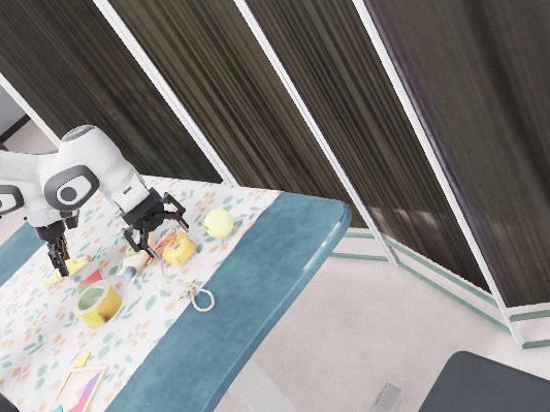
### Check whether the width of the yellow green tennis ball at (x=220, y=219) is under 0.12 m.
Yep.

### Measure the width of the yellow tape roll at (x=99, y=309) from the image. (Unit: metres) Round it.
About 0.1 m.

### Say the depth of the orange snack bag at (x=174, y=233). (Unit: metres) Round it.
About 1.4 m.

